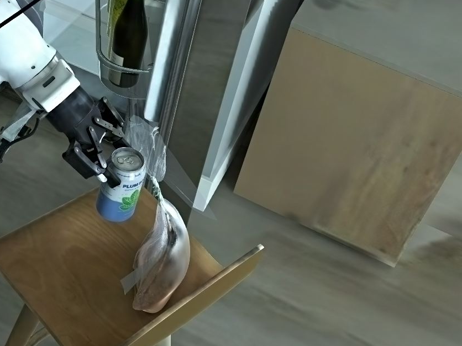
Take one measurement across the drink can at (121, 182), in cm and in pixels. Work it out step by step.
Actual size ≈ 12.7 cm
Opposite edges: (112, 221), (130, 148)
Size in the image = √((130 - 112)² + (221 - 148)²) = 75 px
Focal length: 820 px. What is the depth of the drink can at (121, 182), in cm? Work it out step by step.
Distance from the camera = focal length · actual size / size in the image = 820 · 12.7 / 75 = 138.9 cm
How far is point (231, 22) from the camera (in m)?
1.61
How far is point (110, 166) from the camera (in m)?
1.28
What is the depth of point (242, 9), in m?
1.59
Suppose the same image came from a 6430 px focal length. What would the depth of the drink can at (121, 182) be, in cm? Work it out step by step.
Distance from the camera = focal length · actual size / size in the image = 6430 · 12.7 / 75 = 1088.8 cm
